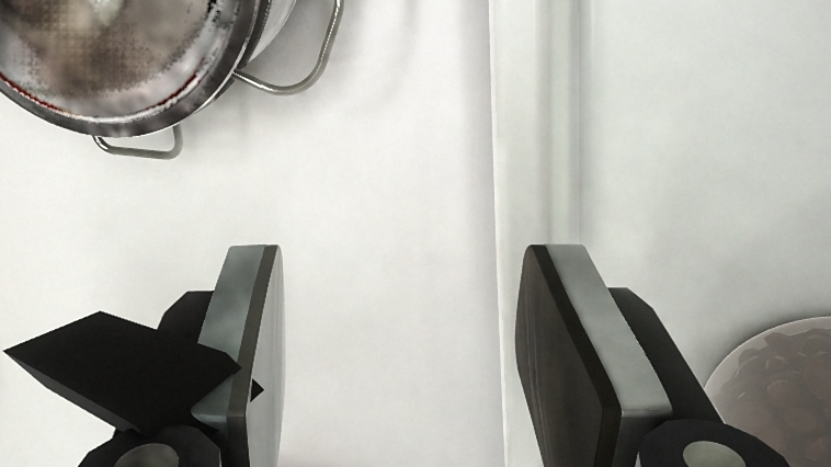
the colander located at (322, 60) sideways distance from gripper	left 1.5 centimeters
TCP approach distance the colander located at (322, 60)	8.3 centimeters
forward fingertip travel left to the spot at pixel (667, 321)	8.8 centimeters
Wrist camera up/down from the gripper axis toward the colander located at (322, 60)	up
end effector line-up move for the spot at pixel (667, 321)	right 7.9 centimeters, down 6.2 centimeters
